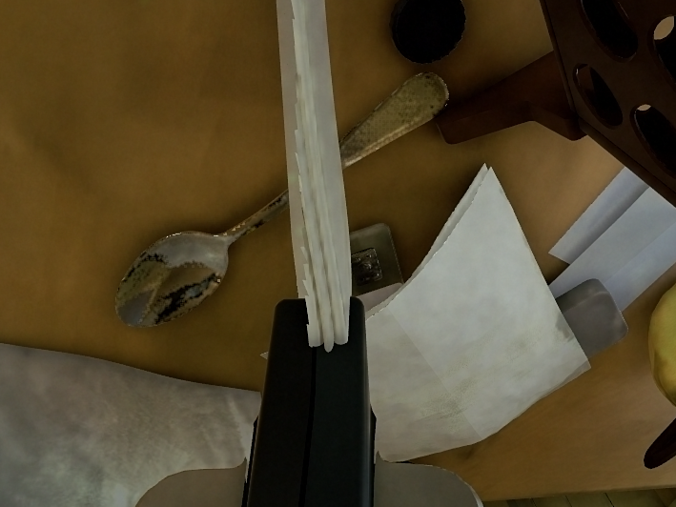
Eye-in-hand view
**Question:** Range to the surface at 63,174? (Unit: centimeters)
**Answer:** ~26.2 cm

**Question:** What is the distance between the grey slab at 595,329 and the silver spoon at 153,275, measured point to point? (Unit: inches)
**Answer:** ~10.1 in

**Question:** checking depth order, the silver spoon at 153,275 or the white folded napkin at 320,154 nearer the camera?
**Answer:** the white folded napkin

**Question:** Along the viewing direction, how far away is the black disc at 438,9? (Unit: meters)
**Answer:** ~0.246 m

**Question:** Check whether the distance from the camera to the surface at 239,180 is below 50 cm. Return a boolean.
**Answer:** true

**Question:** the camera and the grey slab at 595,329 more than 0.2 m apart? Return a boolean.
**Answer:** true

